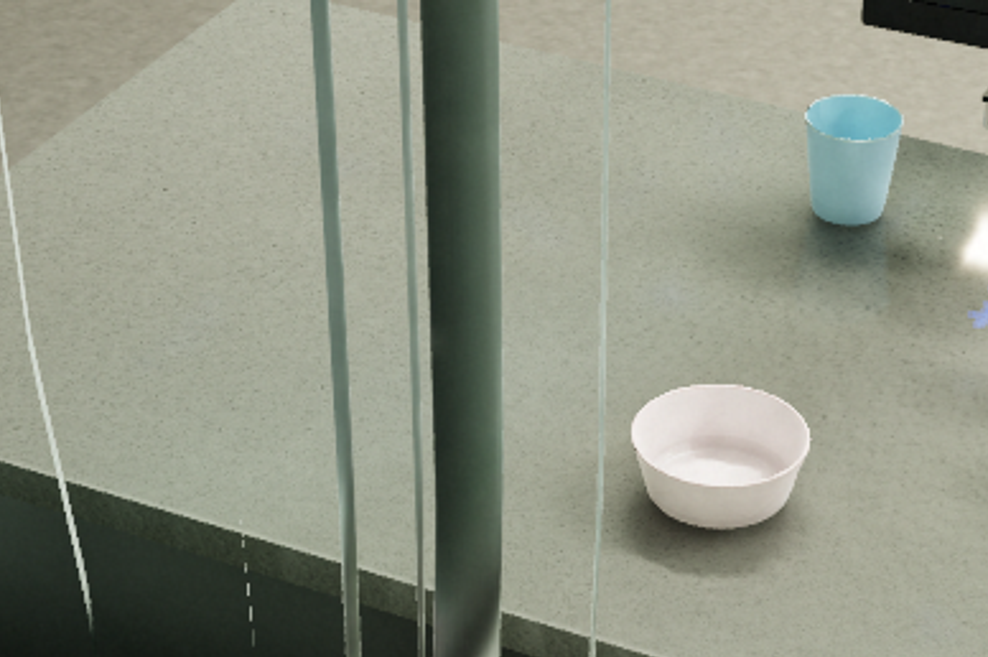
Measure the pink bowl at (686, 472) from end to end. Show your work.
Real span ≈ 12.0 cm
Edge pixels: (636, 457), (804, 457)
Apparent span = 804 - 636 = 168 px
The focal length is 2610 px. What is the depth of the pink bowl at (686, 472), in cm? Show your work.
Depth = focal length × real span / apparent span = 2610 × 12.0 / 168 = 186.4 cm
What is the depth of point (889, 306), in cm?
202.0
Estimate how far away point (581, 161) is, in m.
2.180
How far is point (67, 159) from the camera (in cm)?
214.0
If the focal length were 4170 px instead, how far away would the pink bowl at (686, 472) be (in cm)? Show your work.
Depth = focal length × real span / apparent span = 4170 × 12.0 / 168 = 297.9 cm
